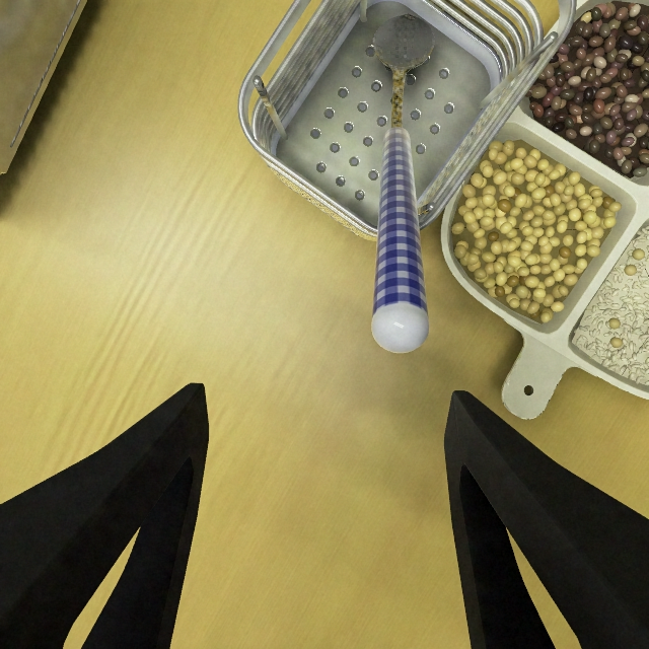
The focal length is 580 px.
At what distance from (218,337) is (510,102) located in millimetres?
178

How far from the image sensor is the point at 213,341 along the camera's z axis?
30.0cm

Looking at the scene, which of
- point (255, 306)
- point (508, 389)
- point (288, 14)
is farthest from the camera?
point (255, 306)

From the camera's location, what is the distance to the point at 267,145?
0.804ft

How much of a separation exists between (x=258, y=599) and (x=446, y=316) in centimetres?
18.4

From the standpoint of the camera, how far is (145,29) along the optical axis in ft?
0.92

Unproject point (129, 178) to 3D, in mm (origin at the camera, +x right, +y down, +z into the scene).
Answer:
(-97, -72, 291)

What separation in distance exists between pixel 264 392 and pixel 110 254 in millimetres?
105

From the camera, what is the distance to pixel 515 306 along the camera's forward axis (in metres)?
0.28

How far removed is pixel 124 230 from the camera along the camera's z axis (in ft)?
0.96

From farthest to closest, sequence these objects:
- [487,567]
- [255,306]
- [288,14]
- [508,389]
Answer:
[255,306] → [508,389] → [288,14] → [487,567]

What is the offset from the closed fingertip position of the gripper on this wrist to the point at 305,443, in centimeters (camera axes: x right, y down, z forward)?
(-1.0, 4.5, 18.7)

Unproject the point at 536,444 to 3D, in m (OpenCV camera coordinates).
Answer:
(0.110, 0.062, 0.303)

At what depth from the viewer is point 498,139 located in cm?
27.8

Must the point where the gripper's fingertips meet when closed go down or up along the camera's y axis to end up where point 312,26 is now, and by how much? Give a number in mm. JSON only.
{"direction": "up", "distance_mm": 124}

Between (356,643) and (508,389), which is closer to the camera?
(508,389)

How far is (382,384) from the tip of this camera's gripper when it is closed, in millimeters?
186

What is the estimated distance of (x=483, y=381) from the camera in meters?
0.30

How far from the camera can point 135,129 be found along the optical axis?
0.944 ft

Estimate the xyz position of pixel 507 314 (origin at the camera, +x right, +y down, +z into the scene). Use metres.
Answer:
(0.086, -0.005, 0.276)

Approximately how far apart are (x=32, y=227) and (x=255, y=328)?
123mm

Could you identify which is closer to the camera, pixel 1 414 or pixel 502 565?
pixel 502 565

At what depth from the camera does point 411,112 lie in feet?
0.90

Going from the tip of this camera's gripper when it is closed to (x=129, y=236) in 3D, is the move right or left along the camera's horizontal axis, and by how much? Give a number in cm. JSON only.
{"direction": "left", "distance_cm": 9.9}

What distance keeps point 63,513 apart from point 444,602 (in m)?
0.30

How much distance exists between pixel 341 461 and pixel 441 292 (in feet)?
0.34

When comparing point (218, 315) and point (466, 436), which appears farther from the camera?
point (218, 315)
